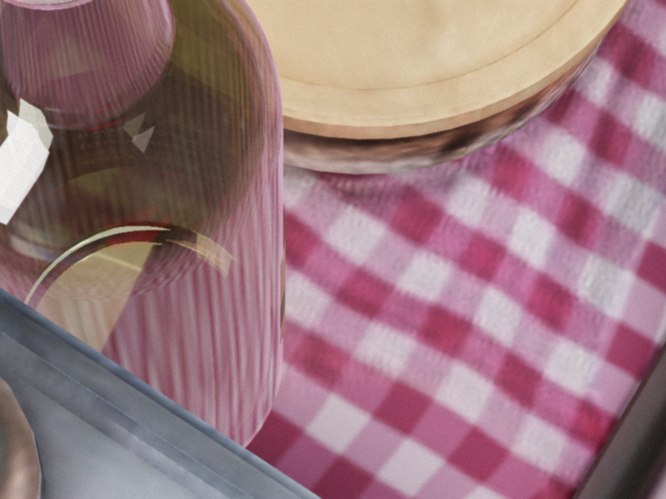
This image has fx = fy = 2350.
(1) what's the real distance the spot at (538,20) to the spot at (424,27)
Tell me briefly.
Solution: Best guess: 29 mm.
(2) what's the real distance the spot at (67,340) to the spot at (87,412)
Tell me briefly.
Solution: Best guess: 15 mm.
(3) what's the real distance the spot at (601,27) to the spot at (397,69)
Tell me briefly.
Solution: Best guess: 52 mm.
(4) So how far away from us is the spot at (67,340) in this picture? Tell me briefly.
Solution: I'd say 355 mm.
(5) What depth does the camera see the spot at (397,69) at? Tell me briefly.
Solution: The camera is 581 mm from the spot at (397,69).
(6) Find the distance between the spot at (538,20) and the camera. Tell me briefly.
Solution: 586 mm or so.
